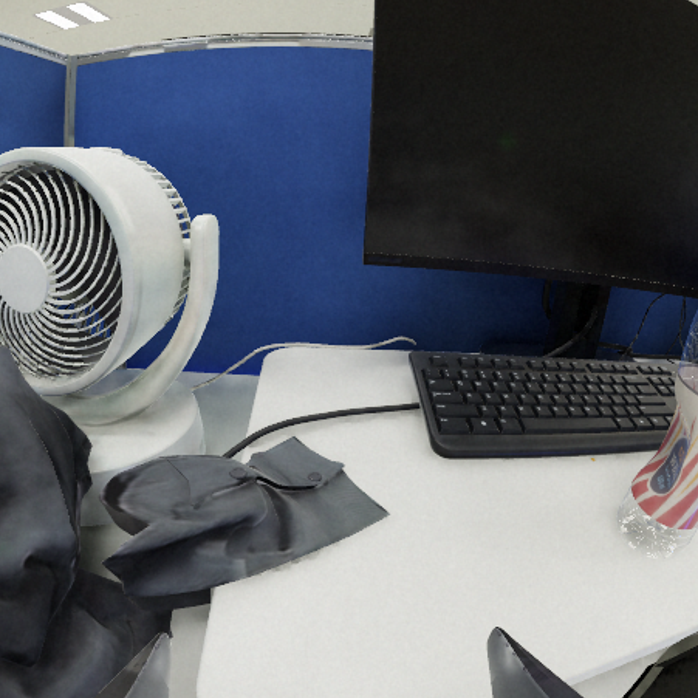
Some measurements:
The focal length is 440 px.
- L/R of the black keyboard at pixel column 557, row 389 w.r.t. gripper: Right
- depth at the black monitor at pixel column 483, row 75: 0.325 metres
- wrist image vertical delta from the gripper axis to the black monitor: Up 0.250 metres
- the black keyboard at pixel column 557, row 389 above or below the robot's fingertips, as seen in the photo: Above
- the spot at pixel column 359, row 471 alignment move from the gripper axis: Right 0.034 metres, down 0.078 metres
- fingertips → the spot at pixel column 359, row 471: 0.238 metres
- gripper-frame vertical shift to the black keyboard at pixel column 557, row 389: Down 0.047 metres
